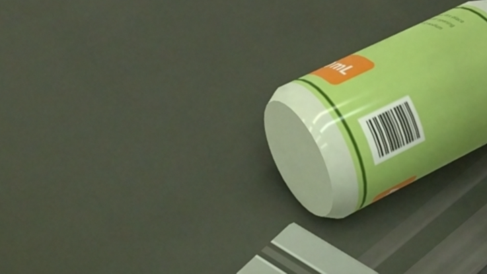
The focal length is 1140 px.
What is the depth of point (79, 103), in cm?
55.5
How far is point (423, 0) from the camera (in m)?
0.60
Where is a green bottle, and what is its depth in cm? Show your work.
Position in the image: (420, 98)
Opposite edges: (386, 39), (443, 165)
Size in pixels = sqrt((443 - 386)**2 + (165 - 39)**2) = 138 px
True size ~ 5.8 cm
Distance = focal length * true size / size in pixels = 1140 * 5.8 / 138 = 47.9 cm
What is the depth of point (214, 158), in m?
0.52
